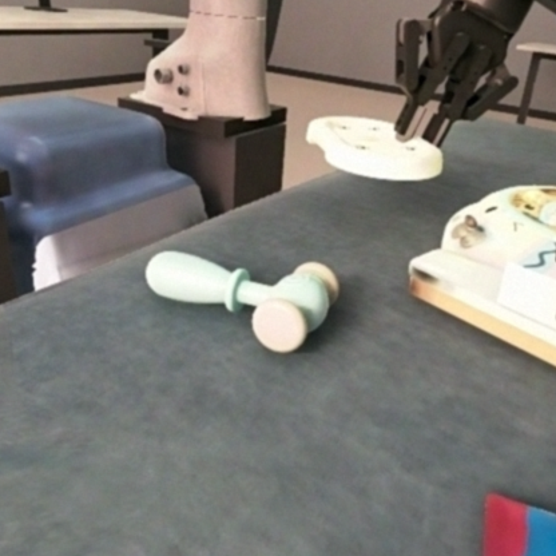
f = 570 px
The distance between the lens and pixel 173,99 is 86.0 cm.
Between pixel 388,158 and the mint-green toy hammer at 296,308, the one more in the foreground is the mint-green toy hammer at 296,308.
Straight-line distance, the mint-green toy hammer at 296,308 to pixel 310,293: 2.2 cm.
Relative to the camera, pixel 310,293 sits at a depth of 34.5 cm.
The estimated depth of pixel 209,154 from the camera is 84.9 cm.
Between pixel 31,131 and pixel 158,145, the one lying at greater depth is pixel 158,145.
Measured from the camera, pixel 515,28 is 47.5 cm away.
